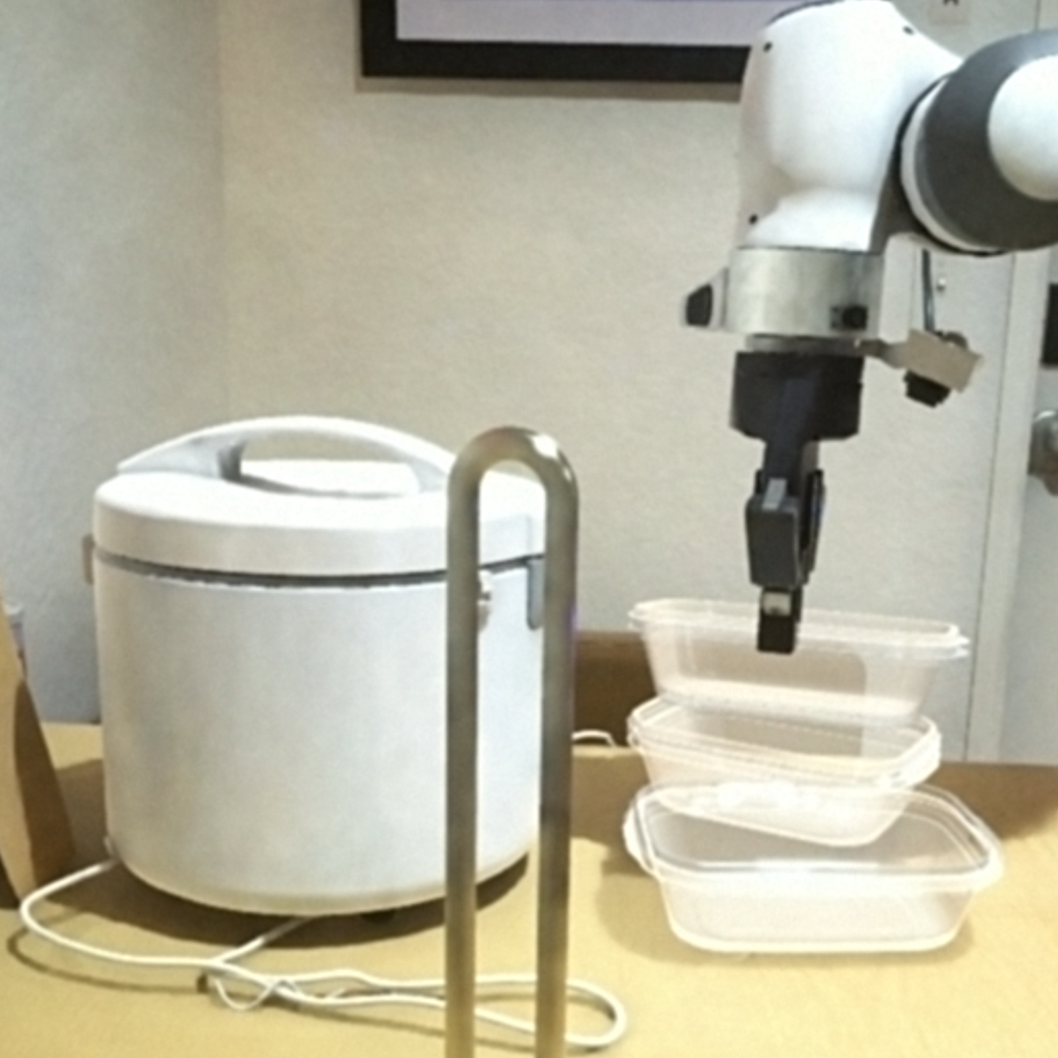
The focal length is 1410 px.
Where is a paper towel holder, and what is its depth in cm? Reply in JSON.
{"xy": [460, 906], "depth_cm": 42.6}
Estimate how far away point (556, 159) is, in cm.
176.9
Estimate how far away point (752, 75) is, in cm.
75.6
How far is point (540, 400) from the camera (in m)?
1.840
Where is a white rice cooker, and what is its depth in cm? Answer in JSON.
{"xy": [250, 690], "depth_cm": 72.4}
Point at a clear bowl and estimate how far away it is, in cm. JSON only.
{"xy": [704, 672], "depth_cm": 86.0}
